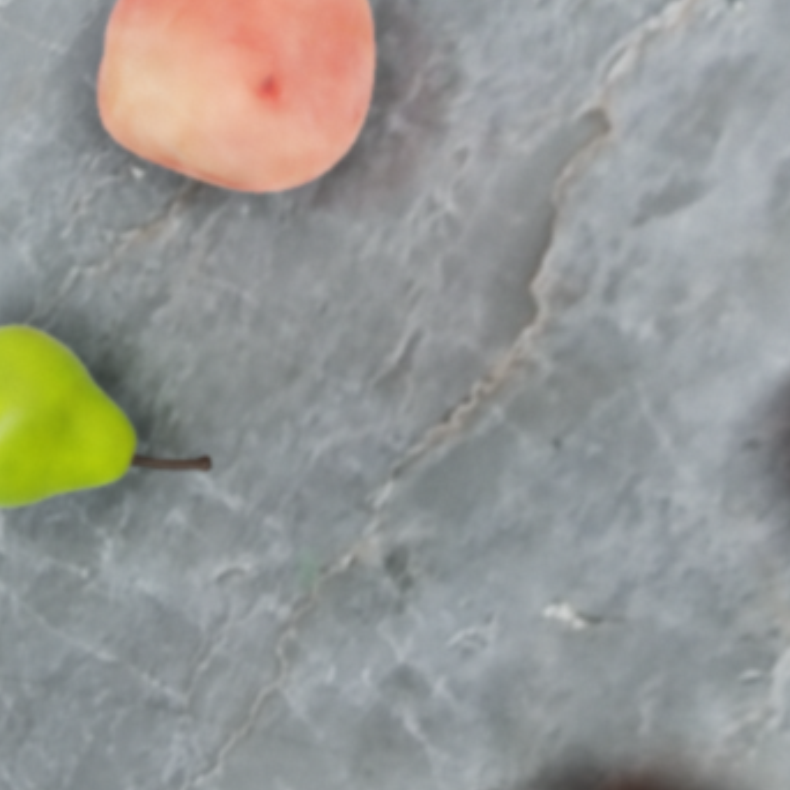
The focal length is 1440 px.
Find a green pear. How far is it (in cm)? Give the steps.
Position in the image: (10, 384)
Edge pixels: (45, 333), (75, 489)
Apparent span = √((75 - 45)² + (489 - 333)²) = 159 px
Physical span ≈ 2.7 cm
Depth = focal length × physical span / apparent span = 1440 × 2.7 / 159 = 24.5 cm
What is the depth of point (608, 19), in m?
0.22
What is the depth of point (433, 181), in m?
0.23
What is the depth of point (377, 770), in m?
0.23
